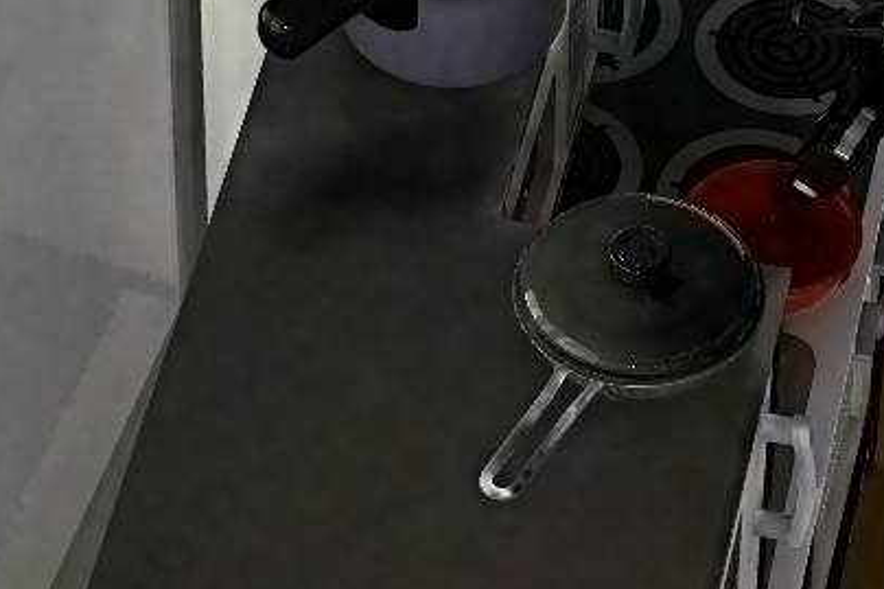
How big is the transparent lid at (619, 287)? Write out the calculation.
Real span ≈ 12.0 cm
Edges: (516, 287), (763, 287)
Span in pixels = 763 - 516 = 247 px
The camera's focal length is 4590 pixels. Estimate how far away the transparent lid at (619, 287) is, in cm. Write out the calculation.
Distance from the camera = focal length · real span / span in pixels = 4590 · 12.0 / 247 = 223.0 cm
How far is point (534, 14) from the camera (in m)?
2.402
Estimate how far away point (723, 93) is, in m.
2.900
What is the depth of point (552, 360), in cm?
226.3
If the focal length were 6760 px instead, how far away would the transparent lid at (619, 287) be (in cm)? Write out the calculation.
Distance from the camera = focal length · real span / span in pixels = 6760 · 12.0 / 247 = 328.4 cm
